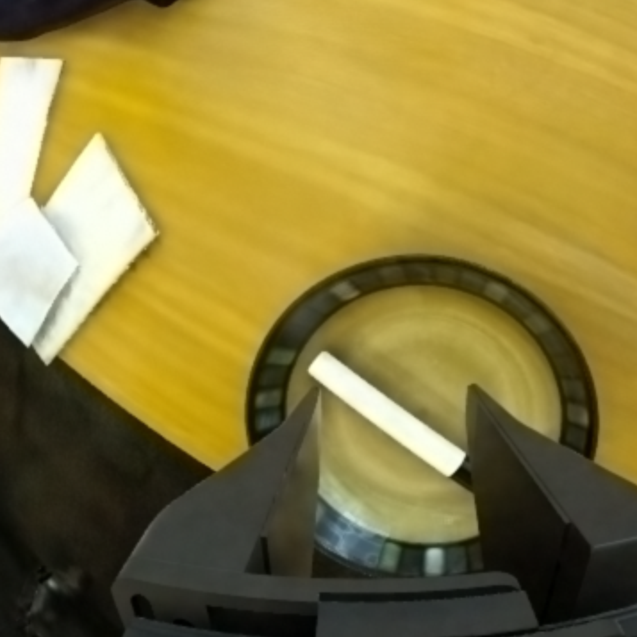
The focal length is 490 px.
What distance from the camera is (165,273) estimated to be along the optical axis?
0.371m

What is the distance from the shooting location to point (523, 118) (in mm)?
268

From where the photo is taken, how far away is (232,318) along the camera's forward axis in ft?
1.164

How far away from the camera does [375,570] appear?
0.919 feet

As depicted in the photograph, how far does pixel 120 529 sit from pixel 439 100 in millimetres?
1640

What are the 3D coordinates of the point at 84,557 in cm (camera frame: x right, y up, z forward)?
(-88.2, -92.4, 157.7)

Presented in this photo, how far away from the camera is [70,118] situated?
1.284ft

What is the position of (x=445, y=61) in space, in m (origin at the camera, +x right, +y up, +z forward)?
(0.081, 0.165, 0.278)

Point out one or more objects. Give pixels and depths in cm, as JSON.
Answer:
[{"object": "small white paper", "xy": [24, 264], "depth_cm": 39.6}, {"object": "white folded paper", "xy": [27, 106], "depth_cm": 40.2}, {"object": "marker", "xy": [423, 443], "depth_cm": 27.8}]

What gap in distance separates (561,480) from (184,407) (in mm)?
337

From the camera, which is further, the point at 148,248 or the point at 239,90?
the point at 148,248

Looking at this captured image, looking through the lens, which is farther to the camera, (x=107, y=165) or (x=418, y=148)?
(x=107, y=165)

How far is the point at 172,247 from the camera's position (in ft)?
1.199

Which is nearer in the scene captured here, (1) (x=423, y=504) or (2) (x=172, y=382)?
(1) (x=423, y=504)

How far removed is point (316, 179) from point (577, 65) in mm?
191

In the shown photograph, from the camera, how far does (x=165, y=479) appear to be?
1.355 metres

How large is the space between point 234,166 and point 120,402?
0.227 m

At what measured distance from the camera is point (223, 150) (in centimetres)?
34.0
